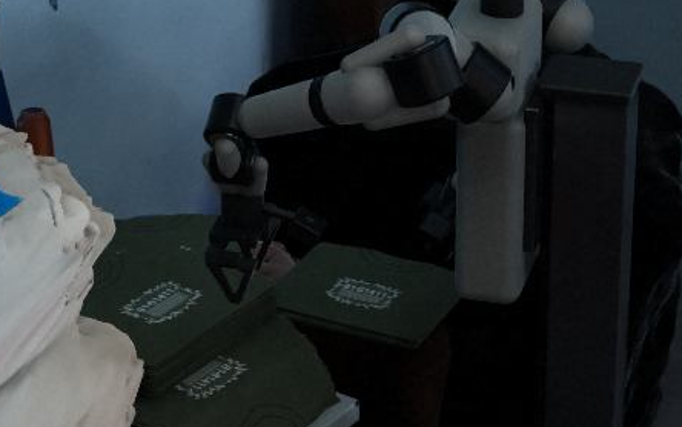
Nearer to camera: the spot at pixel (x=630, y=8), or the spot at pixel (x=475, y=331)?
1) the spot at pixel (x=630, y=8) 2) the spot at pixel (x=475, y=331)
Answer:
2
Which is farther out, the spot at pixel (x=493, y=297) or the spot at pixel (x=288, y=188)?
1) the spot at pixel (x=493, y=297) 2) the spot at pixel (x=288, y=188)
Answer:
2
How far does the camera sit from the spot at pixel (x=667, y=223)?
1) 871 cm 2) 494 cm
Answer:
2
Estimate depth: the spot at pixel (x=576, y=418).
1) 394 cm 2) 184 cm 3) 86 cm 4) 40 cm
Answer:
1
Please report the distance between the lens and the spot at pixel (x=655, y=332).
1) 251 cm 2) 505 cm
Answer:
2
What's the spatial distance between the spot at pixel (x=655, y=332) and the spot at pixel (x=576, y=418)?
1) 408 cm 2) 114 cm 3) 215 cm
Answer:
2
